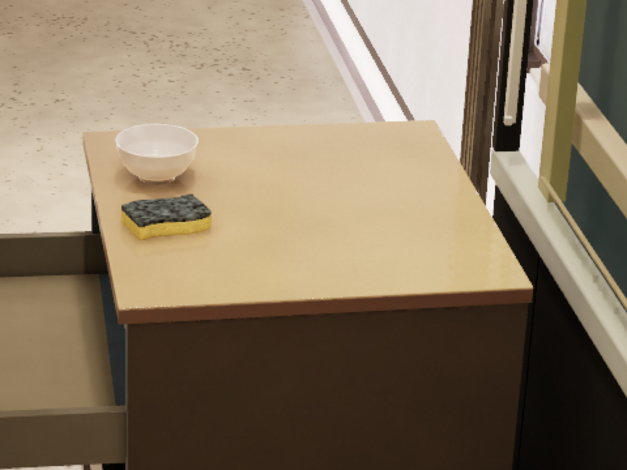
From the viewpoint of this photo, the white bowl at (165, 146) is 3.09 metres away.
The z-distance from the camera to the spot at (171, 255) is 2.83 metres.
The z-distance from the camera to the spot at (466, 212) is 3.00 metres.
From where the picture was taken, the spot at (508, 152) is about 3.36 metres away.
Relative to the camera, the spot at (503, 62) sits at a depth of 3.28 metres.
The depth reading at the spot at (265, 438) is 2.82 metres.
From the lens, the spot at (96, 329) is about 3.12 metres away.
